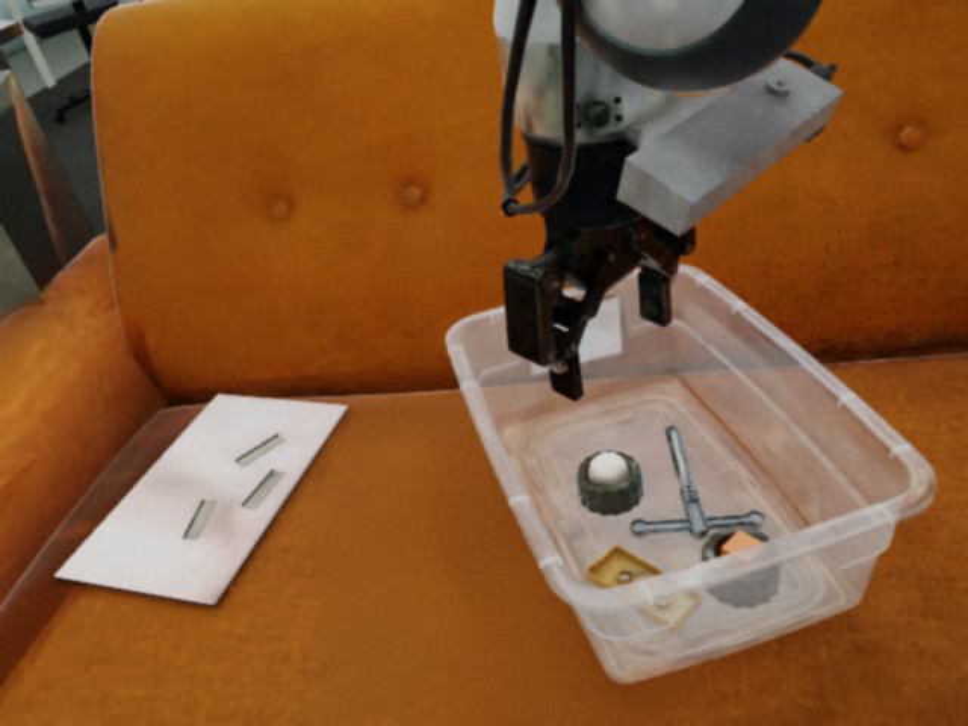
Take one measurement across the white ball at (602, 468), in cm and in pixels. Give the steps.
True span ~ 3.6 cm
Edges: (588, 468), (628, 468)
Span in pixels = 628 - 588 = 40 px
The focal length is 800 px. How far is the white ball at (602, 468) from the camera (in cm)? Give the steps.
Depth = focal length * true span / span in pixels = 800 * 3.6 / 40 = 72.0 cm
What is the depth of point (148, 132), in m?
0.986
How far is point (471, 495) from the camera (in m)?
0.793
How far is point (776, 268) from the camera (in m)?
0.849
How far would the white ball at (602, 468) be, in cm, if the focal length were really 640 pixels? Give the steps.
Depth = focal length * true span / span in pixels = 640 * 3.6 / 40 = 57.6 cm
